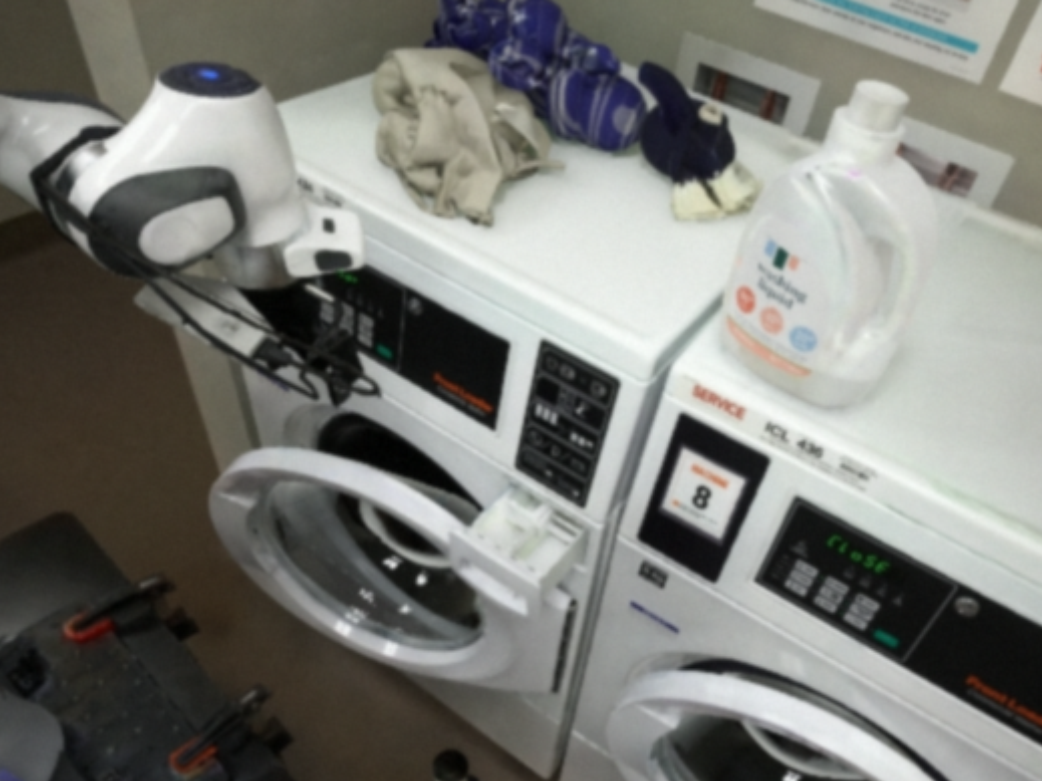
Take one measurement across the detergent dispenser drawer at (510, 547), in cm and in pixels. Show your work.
True size: about 13.5 cm
Edges: (471, 524), (562, 579)
Size in pixels = sqrt((562 - 471)^2 + (579 - 524)^2) = 106 px
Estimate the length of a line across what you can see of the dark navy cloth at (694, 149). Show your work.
True size: about 23.0 cm
Edges: (652, 62), (727, 216)
Size in pixels = sqrt((727 - 652)^2 + (216 - 62)^2) = 171 px
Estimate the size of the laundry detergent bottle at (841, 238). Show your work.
True size: about 26.7 cm
Edges: (777, 389), (887, 132)
Size in pixels = sqrt((887 - 777)^2 + (389 - 132)^2) = 280 px
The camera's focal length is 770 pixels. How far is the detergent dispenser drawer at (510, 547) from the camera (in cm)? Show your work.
Distance from the camera = focal length * true size / size in pixels = 770 * 13.5 / 106 = 98.1 cm
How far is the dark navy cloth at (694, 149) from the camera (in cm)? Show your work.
Distance from the camera = focal length * true size / size in pixels = 770 * 23.0 / 171 = 103.6 cm
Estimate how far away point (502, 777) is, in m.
1.557
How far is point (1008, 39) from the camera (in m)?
1.187
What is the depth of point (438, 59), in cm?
97.5
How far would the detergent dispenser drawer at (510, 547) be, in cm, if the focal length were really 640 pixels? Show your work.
Distance from the camera = focal length * true size / size in pixels = 640 * 13.5 / 106 = 81.5 cm
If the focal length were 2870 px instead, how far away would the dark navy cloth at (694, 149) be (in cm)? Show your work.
Distance from the camera = focal length * true size / size in pixels = 2870 * 23.0 / 171 = 386.0 cm
